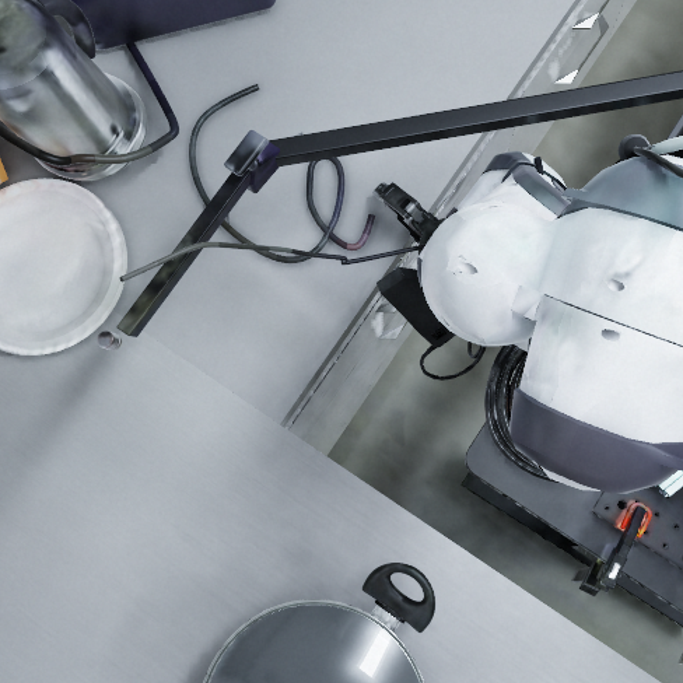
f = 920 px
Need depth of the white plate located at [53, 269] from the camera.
About 1.23 meters
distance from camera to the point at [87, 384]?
About 1.19 meters
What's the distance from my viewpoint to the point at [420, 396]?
About 2.08 meters
